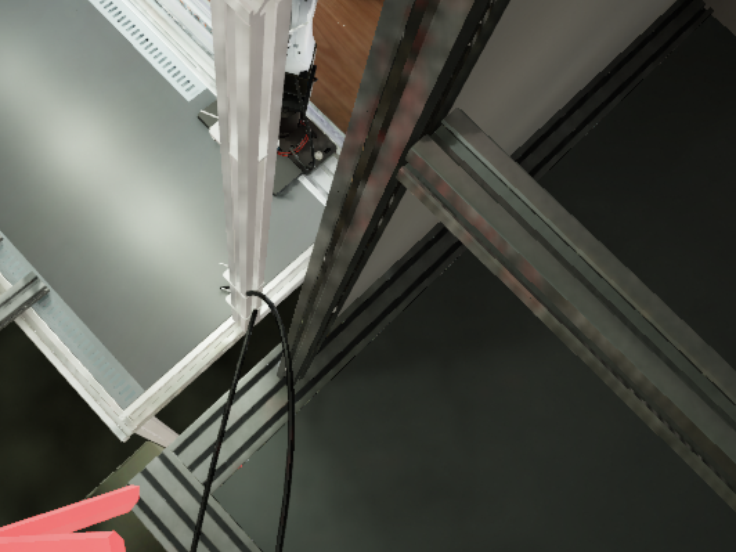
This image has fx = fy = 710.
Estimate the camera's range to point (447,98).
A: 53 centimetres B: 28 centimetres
B
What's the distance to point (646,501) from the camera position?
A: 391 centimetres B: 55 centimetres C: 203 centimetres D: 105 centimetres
D
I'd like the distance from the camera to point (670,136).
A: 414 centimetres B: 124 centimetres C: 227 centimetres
B
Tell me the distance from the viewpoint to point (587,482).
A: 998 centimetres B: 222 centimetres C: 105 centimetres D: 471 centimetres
C
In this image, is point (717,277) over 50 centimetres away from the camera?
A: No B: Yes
B
